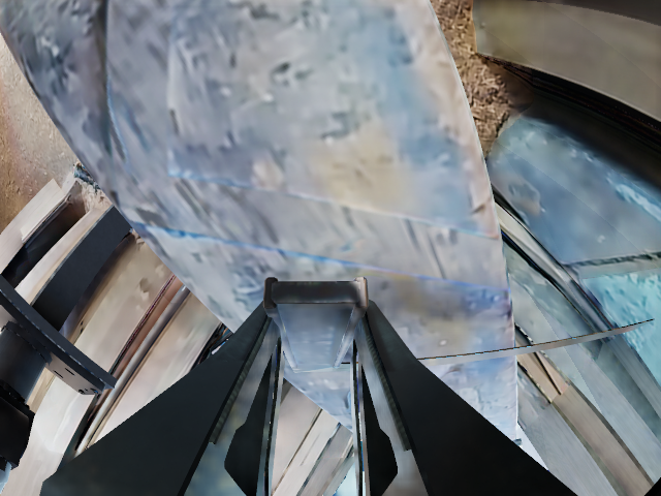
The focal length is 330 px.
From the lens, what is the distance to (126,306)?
78.8 centimetres

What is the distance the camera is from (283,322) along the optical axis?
0.094 metres

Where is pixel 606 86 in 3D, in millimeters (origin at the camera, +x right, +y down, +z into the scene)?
(333, -195, 271)

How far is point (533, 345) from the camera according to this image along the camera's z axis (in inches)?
7.02

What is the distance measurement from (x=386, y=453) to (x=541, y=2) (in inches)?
20.75

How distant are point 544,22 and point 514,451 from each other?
0.515 meters

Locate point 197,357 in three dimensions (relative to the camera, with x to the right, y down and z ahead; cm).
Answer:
(-37.6, 30.9, 86.1)

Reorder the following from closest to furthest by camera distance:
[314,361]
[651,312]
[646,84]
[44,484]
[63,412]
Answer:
[44,484], [314,361], [646,84], [651,312], [63,412]

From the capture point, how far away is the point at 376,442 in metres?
0.079

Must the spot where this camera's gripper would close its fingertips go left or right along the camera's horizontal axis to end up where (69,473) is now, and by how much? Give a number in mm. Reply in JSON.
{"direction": "left", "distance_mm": 31}

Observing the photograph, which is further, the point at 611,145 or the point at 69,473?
the point at 611,145

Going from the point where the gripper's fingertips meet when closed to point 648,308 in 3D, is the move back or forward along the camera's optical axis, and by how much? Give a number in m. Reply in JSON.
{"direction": "forward", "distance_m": 0.201}

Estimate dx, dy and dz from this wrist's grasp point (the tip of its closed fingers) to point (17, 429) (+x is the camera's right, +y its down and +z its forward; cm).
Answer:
(-27.1, 13.8, 6.7)

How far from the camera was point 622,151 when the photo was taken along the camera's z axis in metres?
0.345

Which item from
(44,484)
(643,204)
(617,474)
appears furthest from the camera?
(617,474)

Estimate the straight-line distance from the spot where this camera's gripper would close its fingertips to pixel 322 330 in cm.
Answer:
0.5

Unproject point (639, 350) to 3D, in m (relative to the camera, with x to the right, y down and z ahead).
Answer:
(0.424, 0.141, 0.302)

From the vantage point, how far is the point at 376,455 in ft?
0.251

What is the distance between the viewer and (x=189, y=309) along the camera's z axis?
896 mm

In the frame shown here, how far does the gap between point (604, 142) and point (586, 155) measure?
0.055m

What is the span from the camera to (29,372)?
21.6 centimetres

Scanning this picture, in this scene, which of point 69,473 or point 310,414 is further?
point 310,414

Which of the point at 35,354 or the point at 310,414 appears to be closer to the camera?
the point at 35,354

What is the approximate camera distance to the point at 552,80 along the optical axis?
16.78 inches

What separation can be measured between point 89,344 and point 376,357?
0.941 meters

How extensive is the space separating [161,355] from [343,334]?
891 mm

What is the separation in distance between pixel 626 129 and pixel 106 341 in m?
1.176
